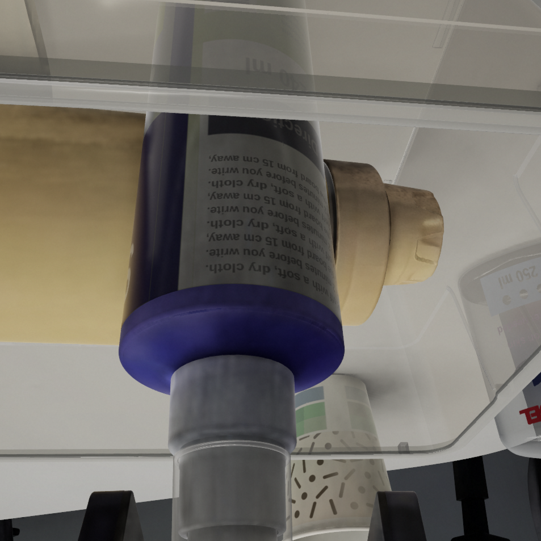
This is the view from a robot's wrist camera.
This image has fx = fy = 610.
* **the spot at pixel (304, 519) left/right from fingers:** 2.5 cm to the right
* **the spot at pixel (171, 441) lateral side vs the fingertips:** Left
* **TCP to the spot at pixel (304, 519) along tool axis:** 15.5 cm
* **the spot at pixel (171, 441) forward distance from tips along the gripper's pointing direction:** 1.3 cm
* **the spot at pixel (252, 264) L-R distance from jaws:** 0.1 cm to the left
